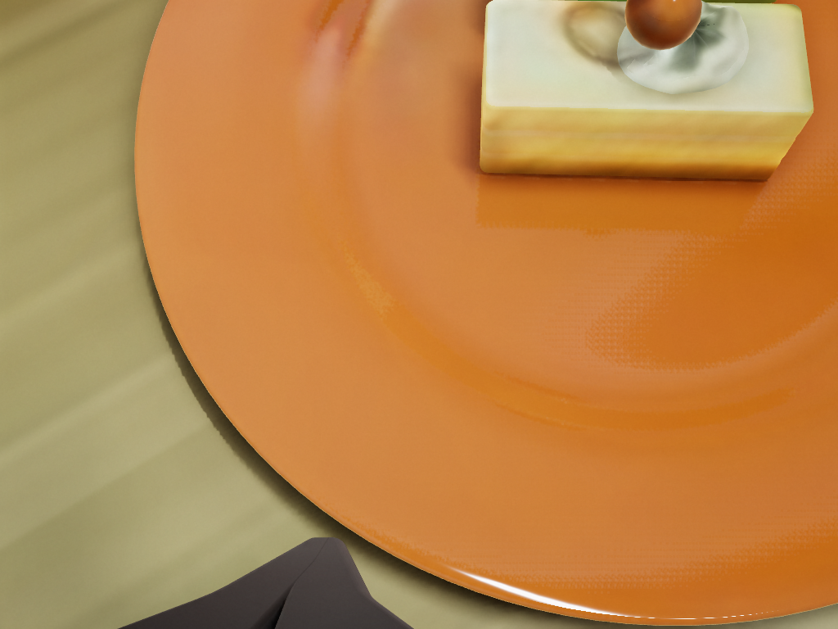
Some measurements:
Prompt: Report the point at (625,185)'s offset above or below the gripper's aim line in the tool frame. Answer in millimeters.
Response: up 37 mm

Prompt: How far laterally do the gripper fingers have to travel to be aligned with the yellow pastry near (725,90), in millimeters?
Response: right 73 mm

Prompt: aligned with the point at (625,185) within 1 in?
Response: nope

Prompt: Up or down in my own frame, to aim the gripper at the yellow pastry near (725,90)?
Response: up

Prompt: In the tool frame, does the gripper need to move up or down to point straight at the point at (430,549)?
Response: down

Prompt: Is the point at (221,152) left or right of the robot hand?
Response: left

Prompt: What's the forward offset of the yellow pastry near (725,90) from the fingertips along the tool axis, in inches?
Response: about 3.3 in

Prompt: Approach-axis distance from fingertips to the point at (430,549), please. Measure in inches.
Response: about 1.7 in

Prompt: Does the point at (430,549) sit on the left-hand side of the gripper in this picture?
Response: nope

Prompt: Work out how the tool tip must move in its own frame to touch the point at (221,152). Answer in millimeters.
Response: left 32 mm, up 44 mm, forward 99 mm

